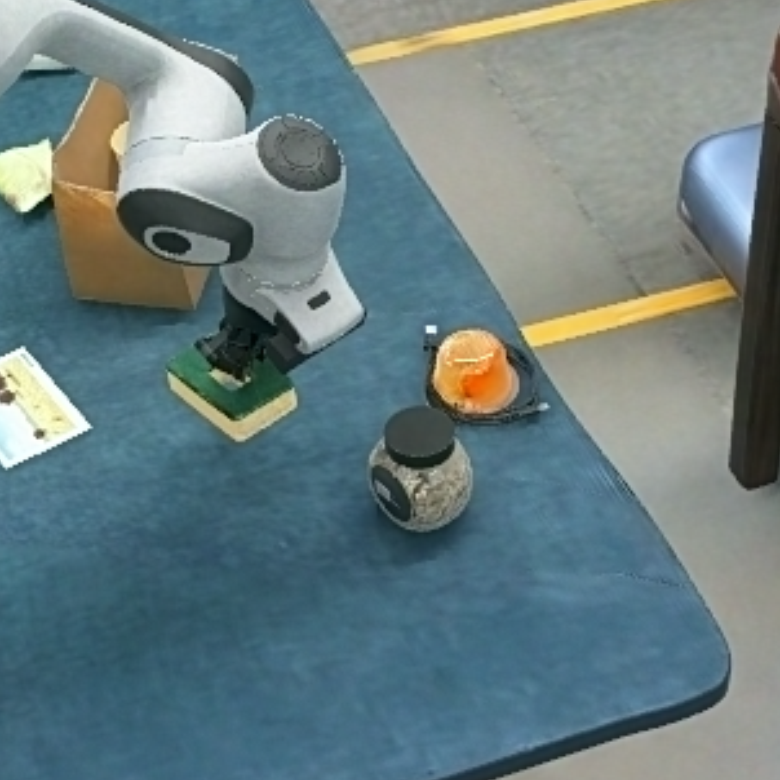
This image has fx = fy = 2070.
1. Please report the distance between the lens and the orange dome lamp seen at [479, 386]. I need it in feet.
6.5
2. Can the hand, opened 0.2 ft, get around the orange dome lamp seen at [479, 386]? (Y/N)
N.
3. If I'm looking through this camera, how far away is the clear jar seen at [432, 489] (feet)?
6.1
